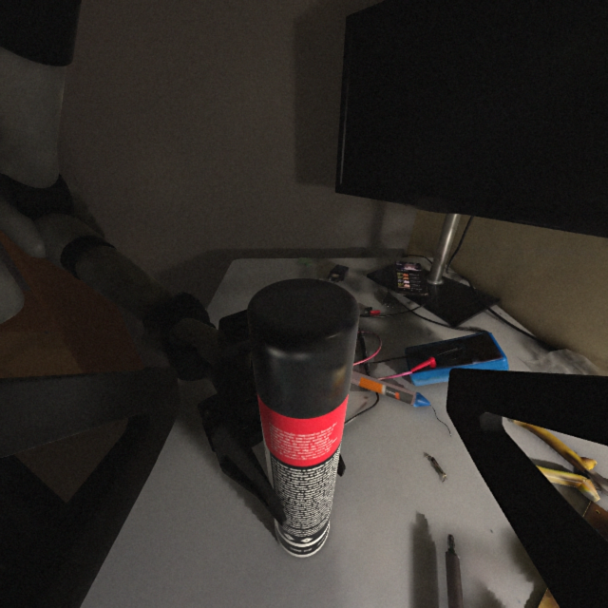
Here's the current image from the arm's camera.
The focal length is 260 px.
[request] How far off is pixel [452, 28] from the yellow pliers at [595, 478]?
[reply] Around 623 mm.
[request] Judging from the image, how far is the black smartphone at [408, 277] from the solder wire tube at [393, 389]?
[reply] About 375 mm apart.
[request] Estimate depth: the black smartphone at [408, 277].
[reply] Approximately 659 mm.
